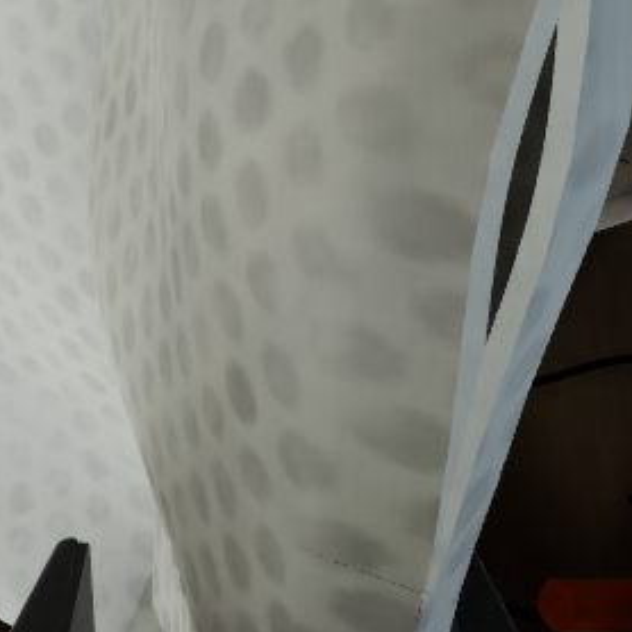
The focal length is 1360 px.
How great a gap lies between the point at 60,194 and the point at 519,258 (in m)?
0.098

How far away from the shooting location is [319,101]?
78mm

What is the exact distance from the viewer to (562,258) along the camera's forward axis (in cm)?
8.0

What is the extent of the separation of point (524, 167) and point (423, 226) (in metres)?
0.016

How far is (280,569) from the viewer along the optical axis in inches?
3.70

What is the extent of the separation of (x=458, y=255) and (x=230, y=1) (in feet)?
0.080

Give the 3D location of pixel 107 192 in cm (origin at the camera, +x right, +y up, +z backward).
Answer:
(-2.0, 1.2, -12.9)

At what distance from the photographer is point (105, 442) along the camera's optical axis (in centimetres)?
19.7

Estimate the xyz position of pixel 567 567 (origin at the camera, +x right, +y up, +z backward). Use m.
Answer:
(0.263, -0.262, -1.454)

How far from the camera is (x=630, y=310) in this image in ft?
4.399

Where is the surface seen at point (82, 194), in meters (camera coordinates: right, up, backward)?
(-0.028, 0.015, -0.162)

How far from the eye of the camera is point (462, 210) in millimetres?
75

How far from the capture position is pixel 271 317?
3.42 inches

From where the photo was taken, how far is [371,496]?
87 mm

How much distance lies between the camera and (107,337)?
0.434ft
